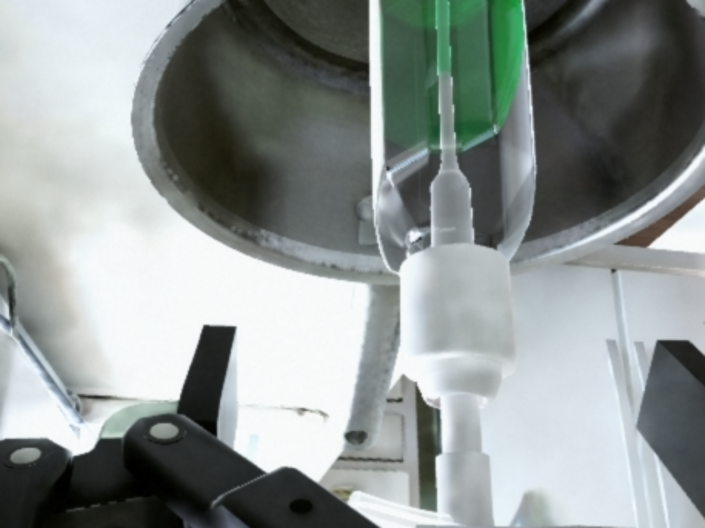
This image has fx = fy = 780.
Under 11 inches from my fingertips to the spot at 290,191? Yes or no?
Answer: Yes.
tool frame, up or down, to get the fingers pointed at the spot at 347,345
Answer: Down.
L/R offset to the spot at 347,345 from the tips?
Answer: 0.5 inches left.
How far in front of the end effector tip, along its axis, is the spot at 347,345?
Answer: Roughly 5.6 inches.
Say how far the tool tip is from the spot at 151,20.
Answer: Roughly 6.9 inches.
